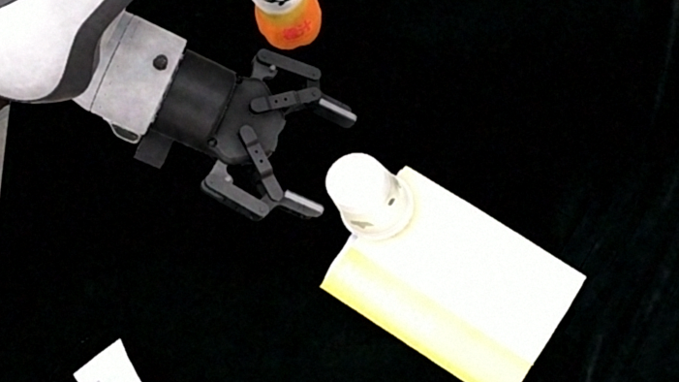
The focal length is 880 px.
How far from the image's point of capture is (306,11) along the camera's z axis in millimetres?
907

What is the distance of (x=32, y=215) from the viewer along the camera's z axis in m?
0.920

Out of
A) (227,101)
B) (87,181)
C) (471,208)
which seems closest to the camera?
(227,101)

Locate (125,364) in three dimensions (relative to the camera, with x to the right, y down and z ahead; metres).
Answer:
(-0.199, 0.163, 0.845)

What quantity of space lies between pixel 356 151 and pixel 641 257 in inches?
11.90

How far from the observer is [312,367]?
2.726ft

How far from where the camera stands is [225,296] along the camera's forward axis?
0.866 meters

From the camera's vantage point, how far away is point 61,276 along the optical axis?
35.19 inches

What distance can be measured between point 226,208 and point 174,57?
211mm

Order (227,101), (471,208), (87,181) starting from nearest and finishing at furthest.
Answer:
(227,101) → (471,208) → (87,181)

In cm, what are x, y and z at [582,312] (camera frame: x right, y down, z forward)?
(23.1, 11.6, 81.5)

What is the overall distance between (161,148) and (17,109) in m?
0.243

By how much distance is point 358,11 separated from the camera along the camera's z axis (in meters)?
0.955

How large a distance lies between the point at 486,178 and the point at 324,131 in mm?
174

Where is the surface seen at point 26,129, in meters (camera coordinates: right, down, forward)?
(-0.323, -0.063, 0.955)

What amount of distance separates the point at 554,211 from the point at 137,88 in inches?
16.04

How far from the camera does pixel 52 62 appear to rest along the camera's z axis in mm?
591

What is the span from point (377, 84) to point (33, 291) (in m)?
0.399

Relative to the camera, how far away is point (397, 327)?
82.6cm

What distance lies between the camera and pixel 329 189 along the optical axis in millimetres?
813

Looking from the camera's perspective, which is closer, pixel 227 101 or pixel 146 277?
pixel 227 101
